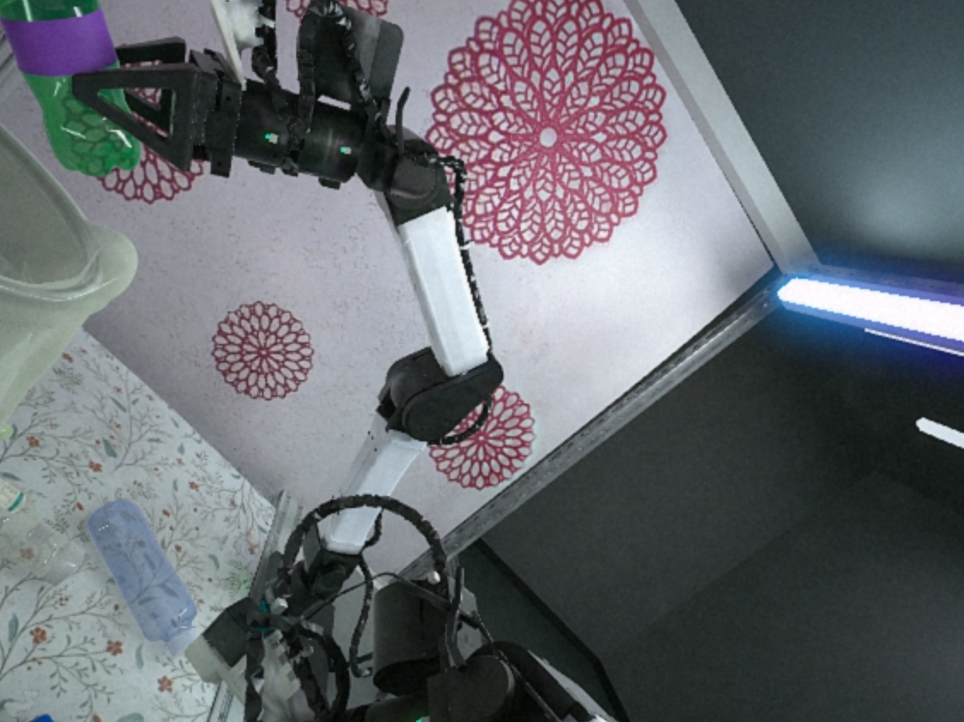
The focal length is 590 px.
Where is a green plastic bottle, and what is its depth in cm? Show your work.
Position in the image: (40, 35)
Edge pixels: (22, 75), (112, 41)
Apparent size = √((112 − 22)² + (75 − 41)²) = 96 px
Physical size ≈ 6.2 cm
Depth = focal length × physical size / apparent size = 590 × 6.2 / 96 = 38.1 cm
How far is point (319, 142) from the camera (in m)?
0.474
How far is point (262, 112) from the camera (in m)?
0.448
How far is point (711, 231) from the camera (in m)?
1.009
